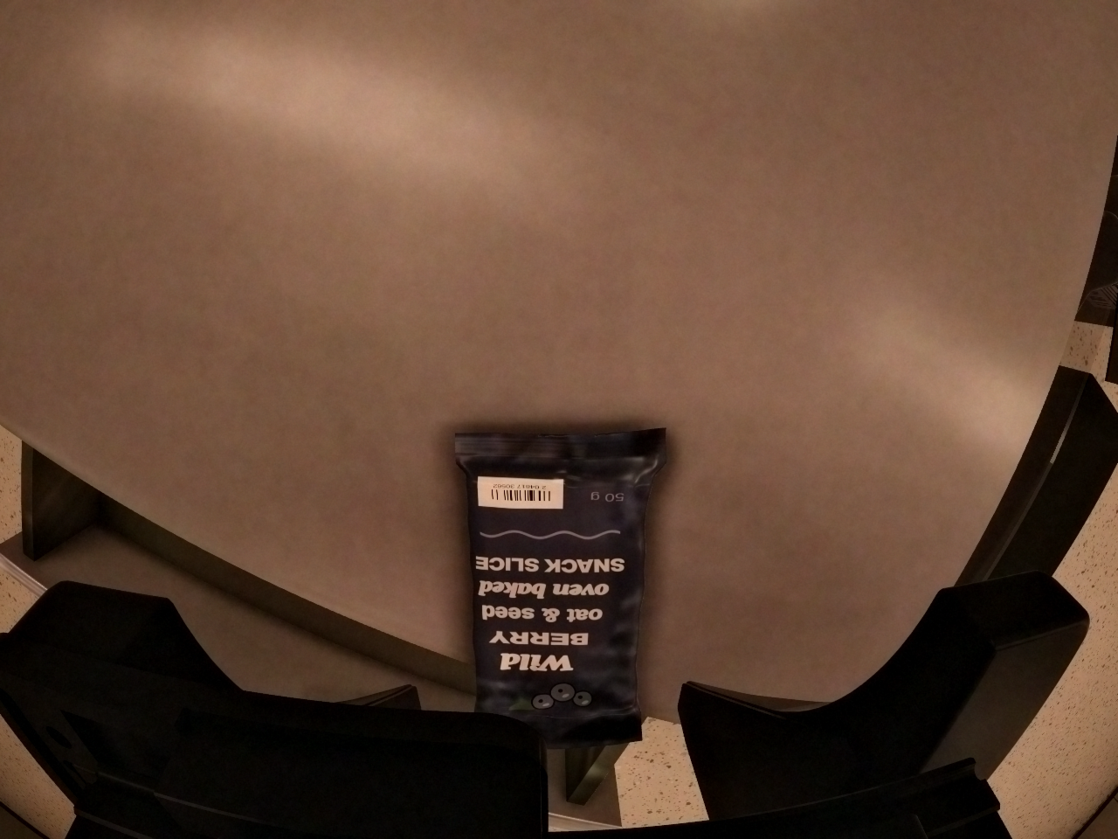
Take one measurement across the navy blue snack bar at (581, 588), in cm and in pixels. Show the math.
Physical span ~ 5.9 cm
Edge pixels: (472, 592), (644, 587)
Span in the image = sqrt((644 - 472)**2 + (592 - 587)**2) = 172 px
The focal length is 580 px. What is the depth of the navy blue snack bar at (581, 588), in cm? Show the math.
Depth = focal length * physical span / span in the image = 580 * 5.9 / 172 = 19.9 cm
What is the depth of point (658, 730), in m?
1.267
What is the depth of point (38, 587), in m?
0.339
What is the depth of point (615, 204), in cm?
17.4
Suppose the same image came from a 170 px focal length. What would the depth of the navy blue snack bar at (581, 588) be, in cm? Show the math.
Depth = focal length * physical span / span in the image = 170 * 5.9 / 172 = 5.8 cm
